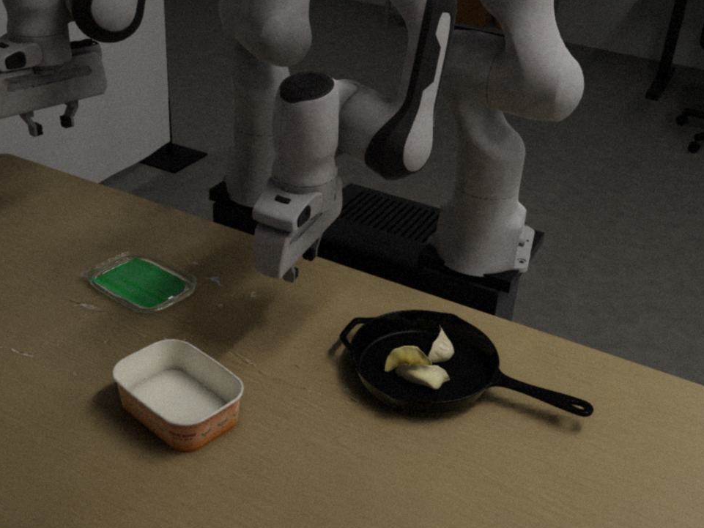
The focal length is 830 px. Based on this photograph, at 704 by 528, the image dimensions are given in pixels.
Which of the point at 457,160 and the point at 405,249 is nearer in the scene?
the point at 457,160

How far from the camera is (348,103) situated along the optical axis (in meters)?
1.10

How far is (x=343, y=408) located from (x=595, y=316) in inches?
68.34

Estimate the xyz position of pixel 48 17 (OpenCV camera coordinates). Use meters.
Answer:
(-0.453, -0.369, 1.253)

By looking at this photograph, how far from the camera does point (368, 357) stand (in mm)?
1216

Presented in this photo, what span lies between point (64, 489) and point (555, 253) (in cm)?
231.2

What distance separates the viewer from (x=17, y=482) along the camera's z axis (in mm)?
988

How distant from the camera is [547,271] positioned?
2891mm

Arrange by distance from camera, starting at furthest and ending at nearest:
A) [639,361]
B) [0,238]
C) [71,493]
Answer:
1. [639,361]
2. [0,238]
3. [71,493]

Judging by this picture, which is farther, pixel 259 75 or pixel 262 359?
pixel 259 75

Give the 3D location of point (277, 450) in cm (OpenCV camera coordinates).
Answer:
(-9.4, 23.5, 105.4)

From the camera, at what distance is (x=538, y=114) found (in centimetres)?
124.0

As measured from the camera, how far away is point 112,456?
3.383 ft

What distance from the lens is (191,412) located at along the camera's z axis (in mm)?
1093

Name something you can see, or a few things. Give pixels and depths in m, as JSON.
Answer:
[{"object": "pale dumpling", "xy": [426, 372], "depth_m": 1.150}, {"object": "food container", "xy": [169, 391], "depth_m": 1.126}, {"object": "black frying pan", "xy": [373, 347], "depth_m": 1.237}]

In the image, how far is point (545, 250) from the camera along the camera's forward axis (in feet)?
9.89

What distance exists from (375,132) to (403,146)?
0.136 feet

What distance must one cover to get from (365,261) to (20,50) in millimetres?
743
